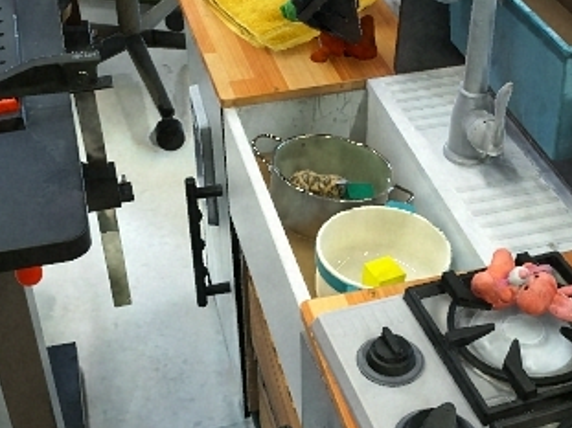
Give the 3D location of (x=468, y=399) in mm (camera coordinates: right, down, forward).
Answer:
(128, 130, 686)

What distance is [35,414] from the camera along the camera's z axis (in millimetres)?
1075

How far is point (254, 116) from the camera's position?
3.507 ft

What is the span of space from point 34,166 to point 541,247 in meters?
0.435

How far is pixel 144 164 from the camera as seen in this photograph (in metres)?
1.959

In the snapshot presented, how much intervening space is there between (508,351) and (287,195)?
0.335m

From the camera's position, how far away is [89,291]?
166.0 centimetres

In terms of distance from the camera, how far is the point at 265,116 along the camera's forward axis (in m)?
1.073

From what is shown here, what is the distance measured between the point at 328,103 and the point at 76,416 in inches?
24.04

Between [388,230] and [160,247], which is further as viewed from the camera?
[160,247]

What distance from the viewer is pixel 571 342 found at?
2.388 ft

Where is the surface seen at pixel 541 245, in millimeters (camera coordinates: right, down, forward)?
(222, 27, 847)

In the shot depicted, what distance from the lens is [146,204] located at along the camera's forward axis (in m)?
1.852

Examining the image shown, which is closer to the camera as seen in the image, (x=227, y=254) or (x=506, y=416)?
(x=506, y=416)

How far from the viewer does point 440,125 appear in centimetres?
99.9

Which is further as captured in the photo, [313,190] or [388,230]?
[313,190]

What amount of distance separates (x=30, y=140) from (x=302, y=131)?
0.436 meters
